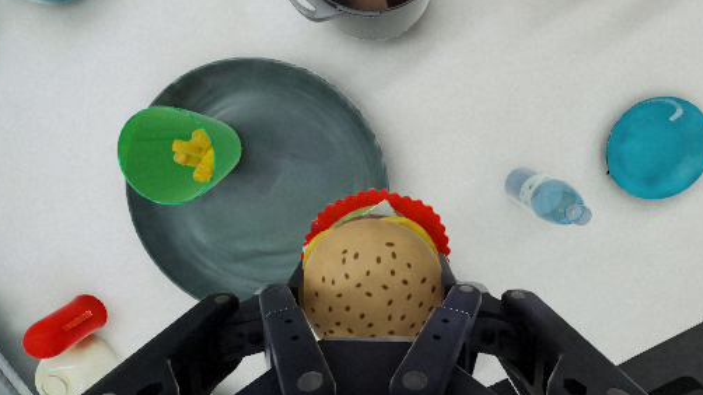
Left of the end effector or right of it, where's the green cup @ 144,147? -> left
How big is the gap between the gripper tips and the teal disc @ 670,133? (Unit: cm) -> 33.0 centimeters
Question for the scene: gripper goes 24 centimeters ahead in its facing direction — is the green cup still beyond it? Write 1 for yes and 0 for no. -> 0
Say whether I should move up or down, in my camera's view, to point at the green cup. -> up
